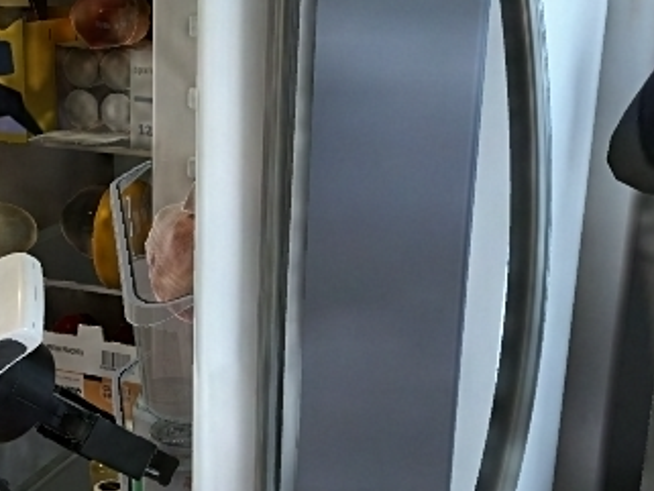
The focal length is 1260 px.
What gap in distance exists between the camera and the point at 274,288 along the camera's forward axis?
72.5 centimetres

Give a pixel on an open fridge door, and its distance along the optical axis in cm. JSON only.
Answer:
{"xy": [379, 108], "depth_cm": 70.4}

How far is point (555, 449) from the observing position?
71.43 inches

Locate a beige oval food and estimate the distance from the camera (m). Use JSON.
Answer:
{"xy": [17, 227], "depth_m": 1.534}

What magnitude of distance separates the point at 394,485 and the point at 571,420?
3.623ft

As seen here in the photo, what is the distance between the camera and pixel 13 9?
1415 mm

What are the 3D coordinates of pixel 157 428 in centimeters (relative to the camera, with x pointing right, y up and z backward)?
(-12.7, -13.8, -93.8)

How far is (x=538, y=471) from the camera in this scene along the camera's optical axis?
1625mm

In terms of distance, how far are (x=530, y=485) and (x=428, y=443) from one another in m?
0.824

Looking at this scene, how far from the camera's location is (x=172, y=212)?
1057 millimetres

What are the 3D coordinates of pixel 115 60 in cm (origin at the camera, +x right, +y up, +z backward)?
(-24.8, 21.7, -146.8)

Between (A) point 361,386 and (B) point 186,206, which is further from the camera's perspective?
(B) point 186,206

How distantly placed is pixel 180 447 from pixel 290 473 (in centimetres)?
16.8

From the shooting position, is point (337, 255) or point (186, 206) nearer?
point (337, 255)

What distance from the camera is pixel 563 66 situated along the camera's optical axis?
1.296 m

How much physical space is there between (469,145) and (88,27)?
0.813 meters

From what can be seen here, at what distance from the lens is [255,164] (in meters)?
0.734

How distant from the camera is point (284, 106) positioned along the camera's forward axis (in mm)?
697
